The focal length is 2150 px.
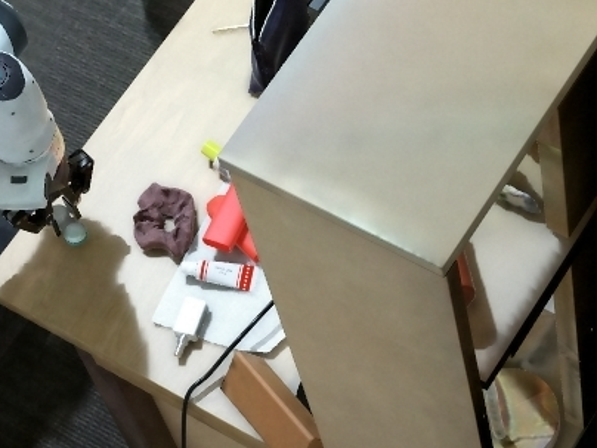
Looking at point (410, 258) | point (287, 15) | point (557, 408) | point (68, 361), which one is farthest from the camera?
point (68, 361)

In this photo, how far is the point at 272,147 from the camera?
2.00 meters

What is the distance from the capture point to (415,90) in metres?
2.00

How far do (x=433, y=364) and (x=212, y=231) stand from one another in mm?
724

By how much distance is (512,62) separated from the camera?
6.576 feet

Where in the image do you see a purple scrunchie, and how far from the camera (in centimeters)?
(175,201), 286.5 centimeters

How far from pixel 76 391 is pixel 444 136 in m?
1.77

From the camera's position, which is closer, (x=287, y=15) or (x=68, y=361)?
(x=287, y=15)

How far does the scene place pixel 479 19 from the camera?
2033 millimetres

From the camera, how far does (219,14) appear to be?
9.915ft

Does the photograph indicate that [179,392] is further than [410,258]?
Yes

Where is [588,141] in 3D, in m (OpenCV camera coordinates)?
(0.287, -0.082, 2.124)

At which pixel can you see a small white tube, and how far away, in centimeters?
(215, 271), 279.3 centimeters

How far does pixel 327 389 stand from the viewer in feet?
7.85

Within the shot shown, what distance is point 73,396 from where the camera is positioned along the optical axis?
3627 mm

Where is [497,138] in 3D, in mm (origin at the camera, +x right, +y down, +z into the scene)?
(182, -78, 1967)

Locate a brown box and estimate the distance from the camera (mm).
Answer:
(278, 430), 2657 mm

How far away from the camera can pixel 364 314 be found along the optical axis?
2129 millimetres

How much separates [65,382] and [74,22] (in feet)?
2.43
